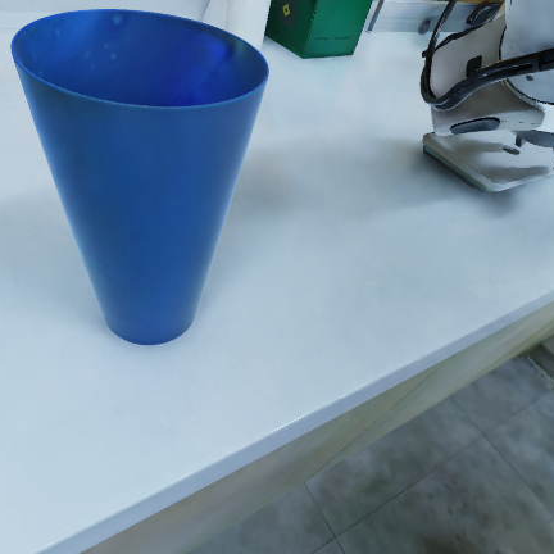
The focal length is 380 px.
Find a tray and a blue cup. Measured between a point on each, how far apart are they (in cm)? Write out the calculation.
Tray: pixel (470, 177), depth ≈ 40.0 cm
Blue cup: pixel (177, 153), depth ≈ 11.9 cm
Gap in the image plane ≈ 28.1 cm
Depth gap = 40.0 − 11.9 = 28.1 cm
Distance = √(gap in the image plane² + depth gap²) = √(28.1² + 28.1²) = 39.7 cm
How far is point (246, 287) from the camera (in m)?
0.27
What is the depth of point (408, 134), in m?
0.47
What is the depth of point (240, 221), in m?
0.31
